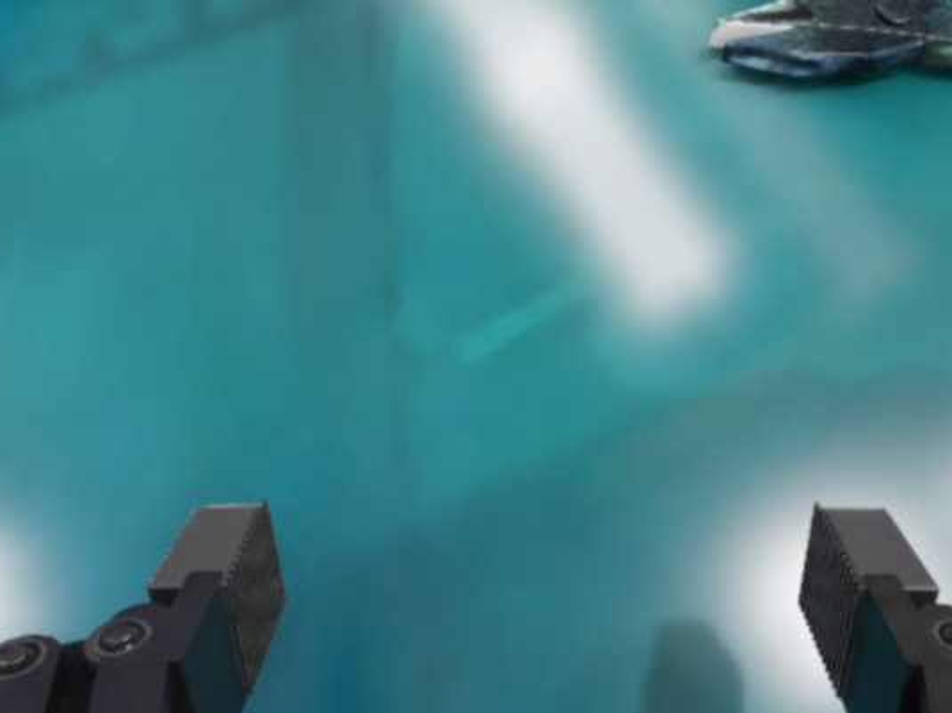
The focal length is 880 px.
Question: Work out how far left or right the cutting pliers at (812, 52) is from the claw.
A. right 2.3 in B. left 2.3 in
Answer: A

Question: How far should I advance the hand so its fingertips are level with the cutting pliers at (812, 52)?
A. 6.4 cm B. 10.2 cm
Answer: B

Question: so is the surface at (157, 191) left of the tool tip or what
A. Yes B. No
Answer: A

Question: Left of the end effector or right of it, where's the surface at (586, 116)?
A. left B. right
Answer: B

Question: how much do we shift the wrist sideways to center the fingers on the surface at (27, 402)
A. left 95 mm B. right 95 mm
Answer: A

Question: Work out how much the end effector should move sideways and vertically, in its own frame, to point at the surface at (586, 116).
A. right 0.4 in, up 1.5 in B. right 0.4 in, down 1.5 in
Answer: A

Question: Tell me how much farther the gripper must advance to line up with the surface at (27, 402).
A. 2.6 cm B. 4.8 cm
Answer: B

